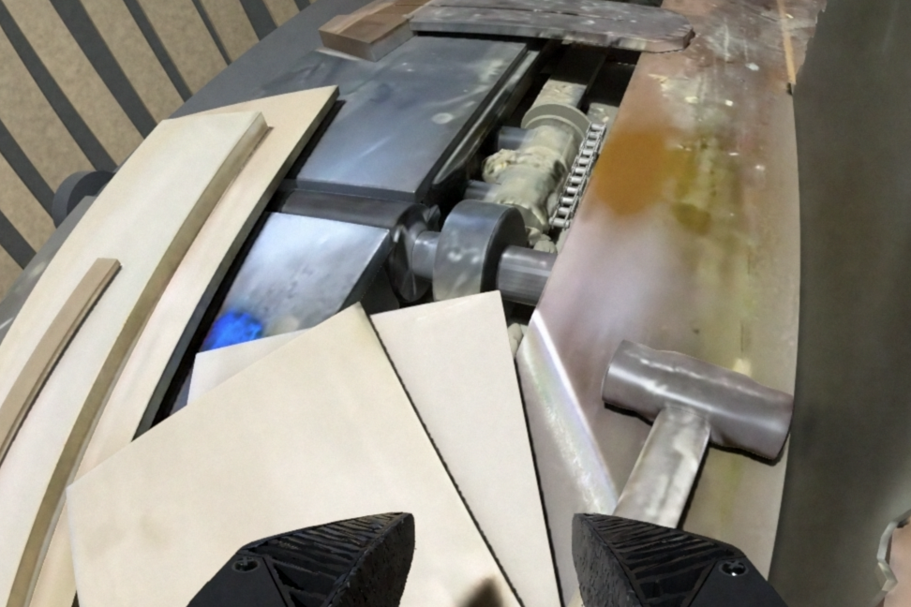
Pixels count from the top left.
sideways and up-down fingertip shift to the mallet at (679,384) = 8.4 centimetres to the right; 2.3 centimetres up.
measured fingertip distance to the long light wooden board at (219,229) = 34.8 centimetres.
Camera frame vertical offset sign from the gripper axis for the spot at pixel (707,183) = Up.
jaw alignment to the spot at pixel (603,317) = 5.8 centimetres to the right; 5.2 centimetres up.
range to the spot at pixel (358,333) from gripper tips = 16.6 centimetres.
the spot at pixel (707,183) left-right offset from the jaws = 14.7 centimetres to the right.
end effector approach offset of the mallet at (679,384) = 10.5 centimetres.
